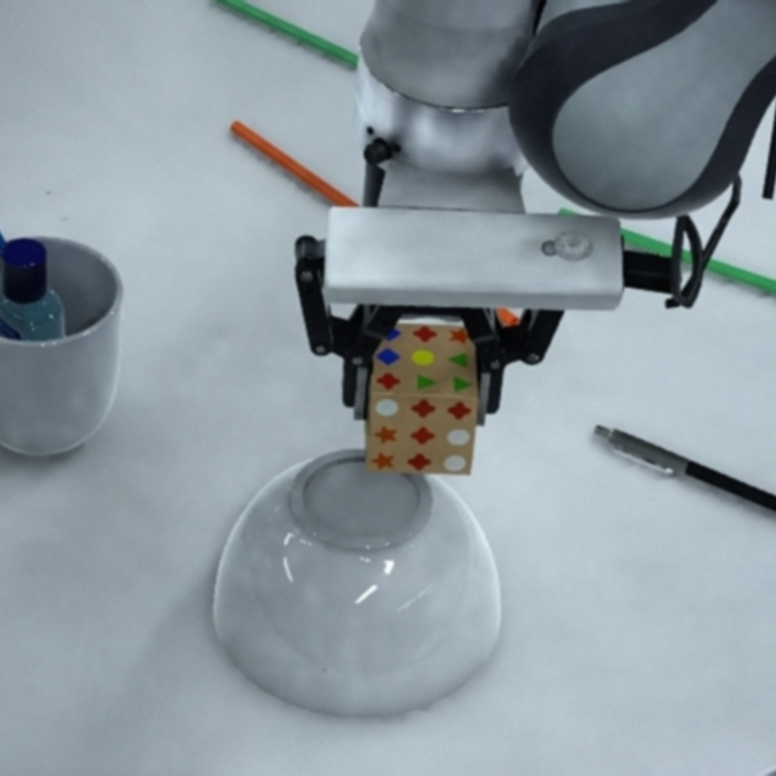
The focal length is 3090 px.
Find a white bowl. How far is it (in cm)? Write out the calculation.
Location: (354, 608)
Edges: (228, 541), (496, 637)
Span in pixels = √((496 - 228)² + (637 - 541)²) = 285 px
Real span ≈ 14.7 cm
Depth = focal length × real span / span in pixels = 3090 × 14.7 / 285 = 159.4 cm
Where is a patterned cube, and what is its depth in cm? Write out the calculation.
Location: (430, 404)
Edges: (418, 473), (425, 325)
Span in pixels = √((425 - 418)² + (473 - 325)²) = 148 px
Real span ≈ 7.5 cm
Depth = focal length × real span / span in pixels = 3090 × 7.5 / 148 = 156.6 cm
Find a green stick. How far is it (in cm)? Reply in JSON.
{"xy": [332, 50], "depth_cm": 200.3}
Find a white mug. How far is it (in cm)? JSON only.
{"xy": [42, 403], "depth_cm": 166.2}
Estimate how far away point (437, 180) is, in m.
1.40
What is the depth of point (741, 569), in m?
1.67
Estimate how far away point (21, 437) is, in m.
1.68
